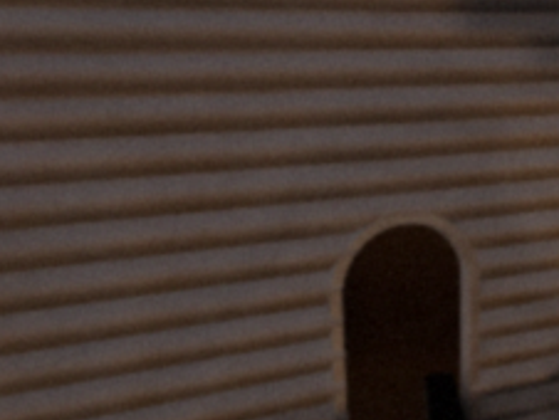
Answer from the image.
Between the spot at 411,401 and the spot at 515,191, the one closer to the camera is the spot at 515,191.
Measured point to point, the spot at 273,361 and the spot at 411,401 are 38 cm apart.
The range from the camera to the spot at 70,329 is 11 cm.
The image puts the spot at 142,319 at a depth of 12 cm.
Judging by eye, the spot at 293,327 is 12 cm from the camera.
